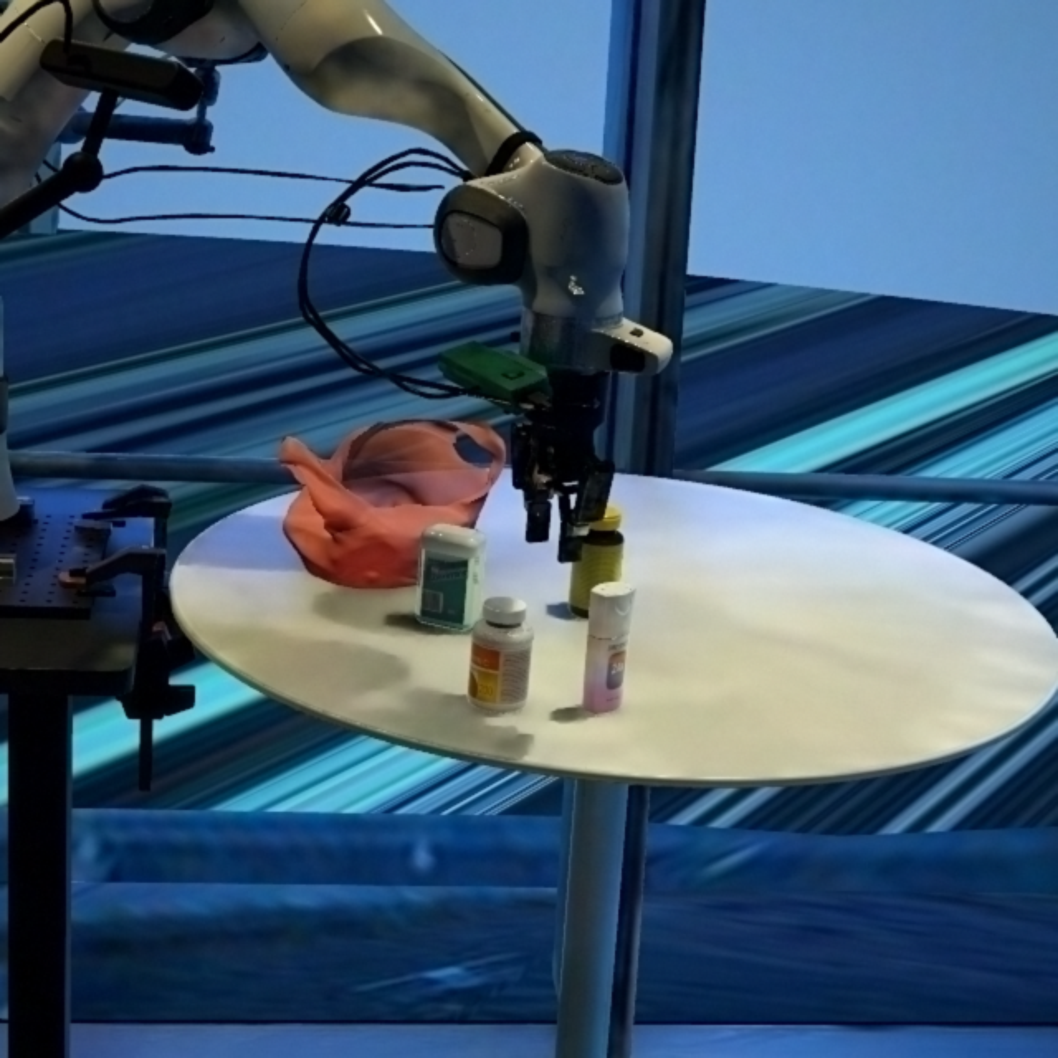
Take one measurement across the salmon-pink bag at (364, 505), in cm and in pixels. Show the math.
Physical size ≈ 20.6 cm
Edge pixels: (287, 511), (485, 498)
Apparent size = √((485 - 287)² + (511 - 498)²) = 198 px
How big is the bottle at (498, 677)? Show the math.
Physical size ≈ 8.0 cm
Edge pixels: (496, 712), (503, 625)
Apparent size = √((503 - 496)² + (712 - 625)²) = 87 px
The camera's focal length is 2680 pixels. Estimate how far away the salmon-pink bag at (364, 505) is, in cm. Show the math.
Depth = focal length × physical size / apparent size = 2680 × 20.6 / 198 = 278.8 cm
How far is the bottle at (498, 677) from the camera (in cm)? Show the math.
Depth = focal length × physical size / apparent size = 2680 × 8.0 / 87 = 246.4 cm
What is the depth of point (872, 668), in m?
2.611
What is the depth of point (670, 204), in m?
3.539
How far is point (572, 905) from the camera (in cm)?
283.0
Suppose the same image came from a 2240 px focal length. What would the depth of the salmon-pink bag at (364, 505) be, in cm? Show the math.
Depth = focal length × physical size / apparent size = 2240 × 20.6 / 198 = 233.1 cm
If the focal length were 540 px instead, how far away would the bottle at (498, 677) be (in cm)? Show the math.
Depth = focal length × physical size / apparent size = 540 × 8.0 / 87 = 49.7 cm
